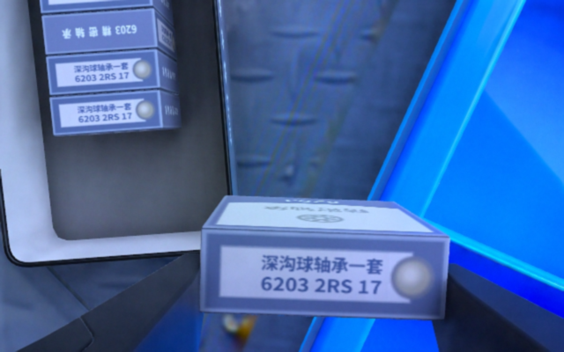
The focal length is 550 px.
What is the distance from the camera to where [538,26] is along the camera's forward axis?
0.869 feet

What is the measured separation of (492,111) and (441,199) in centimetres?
5.0

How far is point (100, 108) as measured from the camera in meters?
0.222

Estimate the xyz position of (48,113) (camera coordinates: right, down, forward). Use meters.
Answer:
(-0.114, -0.030, 0.267)

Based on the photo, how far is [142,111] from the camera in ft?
0.729

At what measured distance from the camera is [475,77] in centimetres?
17.0

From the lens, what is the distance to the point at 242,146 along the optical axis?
0.273 meters

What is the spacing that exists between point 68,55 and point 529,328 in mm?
200

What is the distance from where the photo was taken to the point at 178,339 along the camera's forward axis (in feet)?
0.281

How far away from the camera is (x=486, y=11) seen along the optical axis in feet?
0.553

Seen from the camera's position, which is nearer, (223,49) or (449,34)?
(449,34)

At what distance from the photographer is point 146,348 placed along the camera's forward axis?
71mm

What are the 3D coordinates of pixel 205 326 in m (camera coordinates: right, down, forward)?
(-0.039, 0.078, 0.280)

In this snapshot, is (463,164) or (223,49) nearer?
(223,49)

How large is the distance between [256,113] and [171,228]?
0.235ft

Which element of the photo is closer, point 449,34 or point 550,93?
point 449,34

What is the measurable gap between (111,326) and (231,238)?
3.1cm

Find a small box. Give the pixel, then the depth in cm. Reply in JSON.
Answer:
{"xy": [347, 260], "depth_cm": 9.8}
